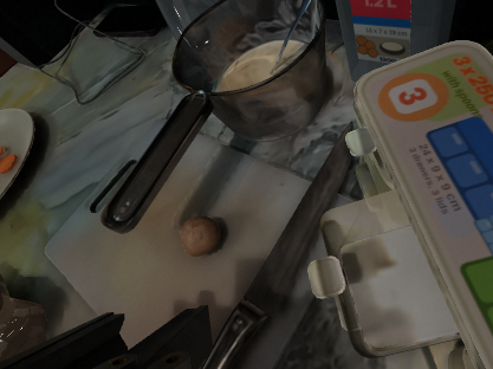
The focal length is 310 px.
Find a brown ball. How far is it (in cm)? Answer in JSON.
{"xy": [193, 235], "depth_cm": 25.2}
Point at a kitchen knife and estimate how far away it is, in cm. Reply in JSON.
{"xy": [241, 325], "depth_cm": 22.0}
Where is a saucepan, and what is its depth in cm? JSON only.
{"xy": [281, 102], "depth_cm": 26.6}
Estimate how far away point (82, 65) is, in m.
0.546
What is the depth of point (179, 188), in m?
0.321
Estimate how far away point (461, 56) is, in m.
0.193
